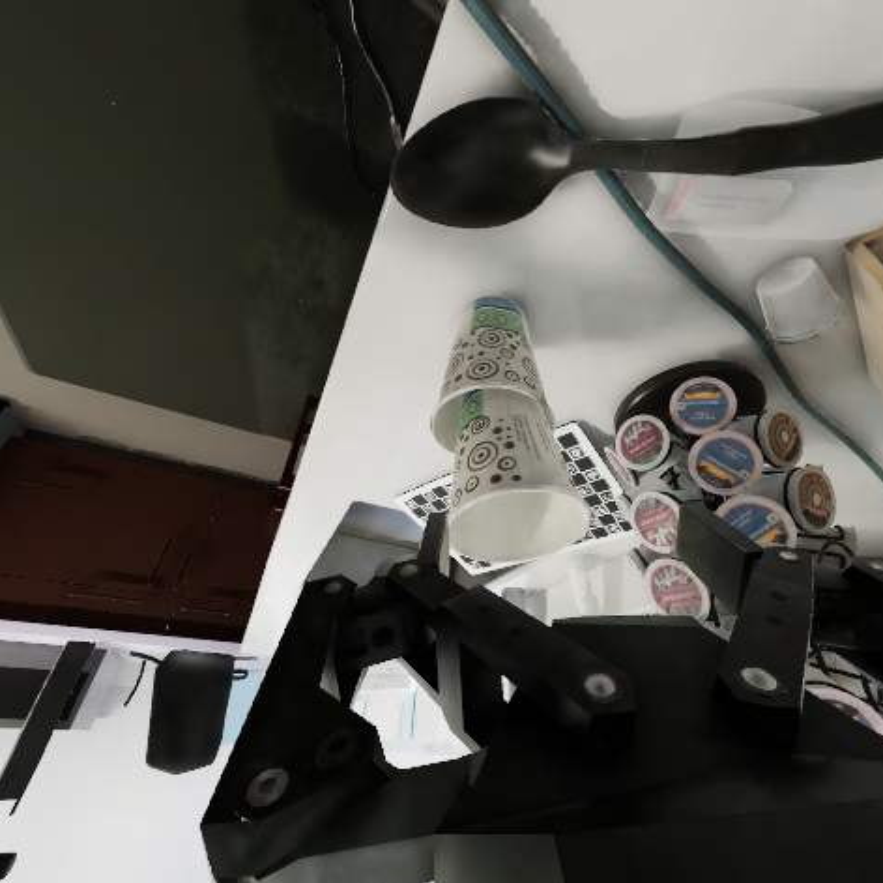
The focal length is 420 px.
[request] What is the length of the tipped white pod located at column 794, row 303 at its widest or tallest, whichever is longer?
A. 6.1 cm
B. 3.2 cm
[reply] A
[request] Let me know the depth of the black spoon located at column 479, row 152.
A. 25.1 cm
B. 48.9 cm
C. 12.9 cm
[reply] A
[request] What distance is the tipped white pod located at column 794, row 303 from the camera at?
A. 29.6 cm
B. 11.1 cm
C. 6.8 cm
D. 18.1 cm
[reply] A
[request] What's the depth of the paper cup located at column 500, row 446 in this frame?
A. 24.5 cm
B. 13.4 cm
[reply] A
